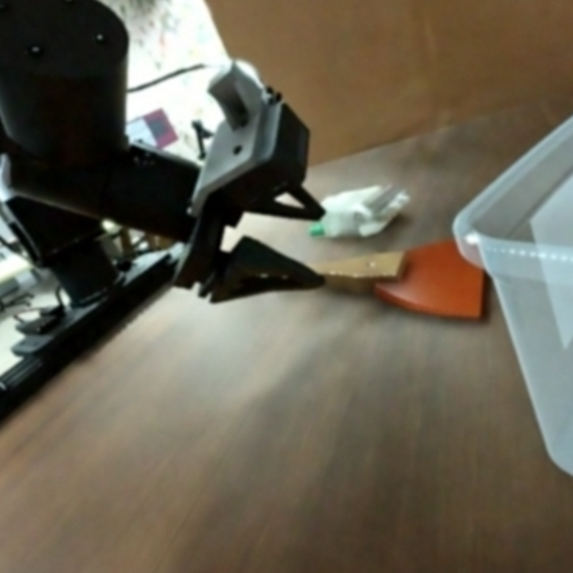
which of the orange scraper located at [457, 291] and pixel [432, 224] does the camera see from farther away
=> pixel [432, 224]
i need the depth for pixel [495, 23]
In meters, please. Digits only.
=> 0.500
delta depth pixel [128, 498] vs pixel [407, 525]? In meters, please. Digits only.
=> 0.060
Which of pixel [89, 461] and pixel [39, 557] is at the greater distance from the camera?
=> pixel [89, 461]
depth of pixel [200, 271]
In meters, please. Digits only.
=> 0.212
How far do you reckon pixel [432, 224] is from the orange scraper located at [457, 291]? In meters, please. Digits only.
=> 0.123
dist pixel [495, 23] to pixel [128, 498]? In meters, please. Digits only.
=> 0.748
